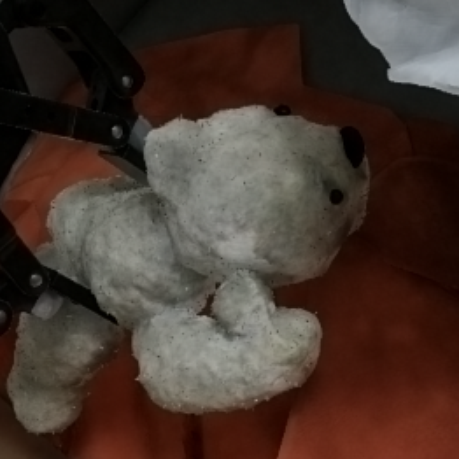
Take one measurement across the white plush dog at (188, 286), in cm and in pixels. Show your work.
True span ≈ 10.4 cm
Opposite edges: (169, 122), (204, 413)
Apparent span = sqrt((204 - 169)^2 + (413 - 122)^2) = 293 px
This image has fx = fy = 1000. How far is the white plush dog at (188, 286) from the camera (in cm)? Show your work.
Distance from the camera = focal length * true span / apparent span = 1000 * 10.4 / 293 = 35.5 cm
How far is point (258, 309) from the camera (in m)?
0.342
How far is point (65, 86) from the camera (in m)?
0.836
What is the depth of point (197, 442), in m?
0.470
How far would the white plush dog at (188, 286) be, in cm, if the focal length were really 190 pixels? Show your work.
Distance from the camera = focal length * true span / apparent span = 190 * 10.4 / 293 = 6.7 cm
